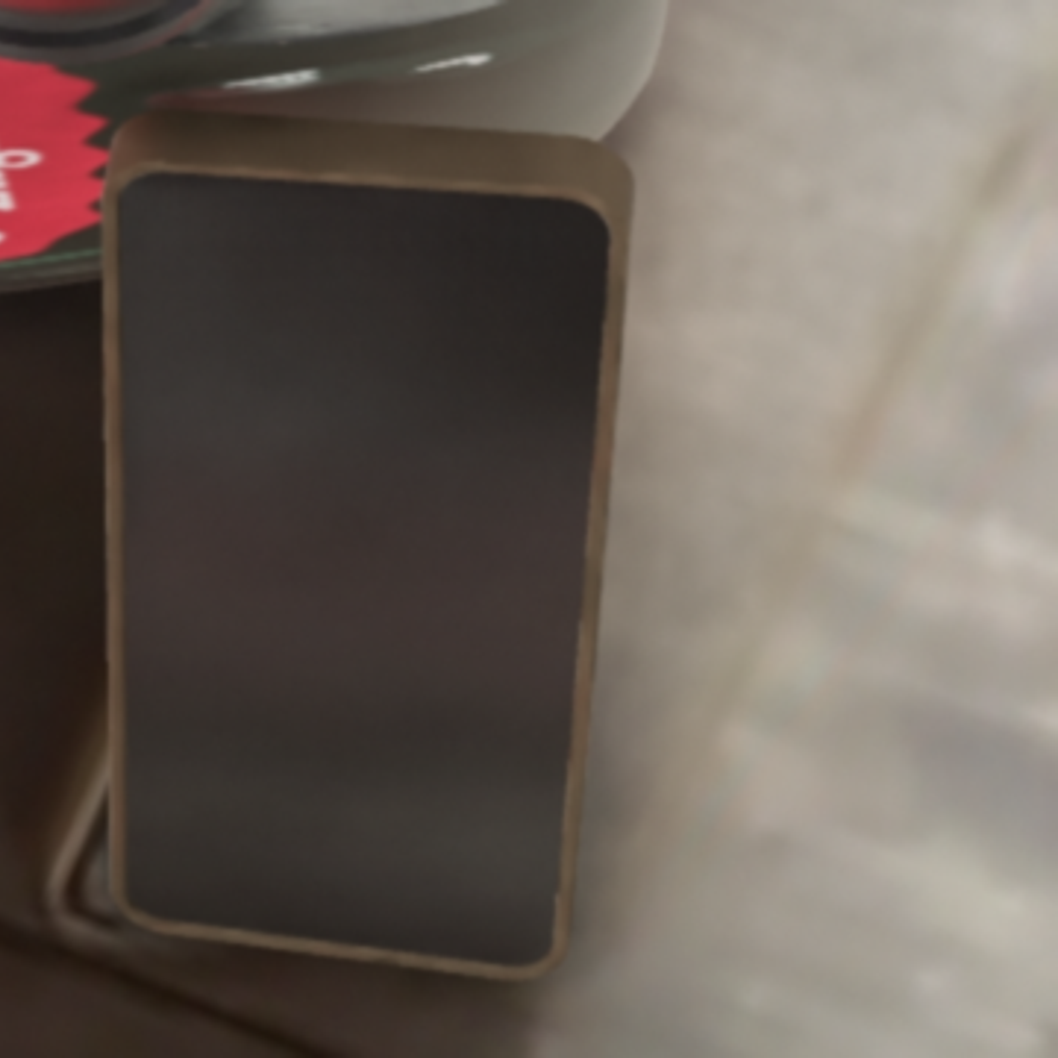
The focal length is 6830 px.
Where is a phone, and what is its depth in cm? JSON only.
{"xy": [448, 295], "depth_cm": 79.3}
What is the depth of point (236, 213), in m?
0.787
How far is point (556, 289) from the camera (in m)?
0.789
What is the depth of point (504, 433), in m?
0.809
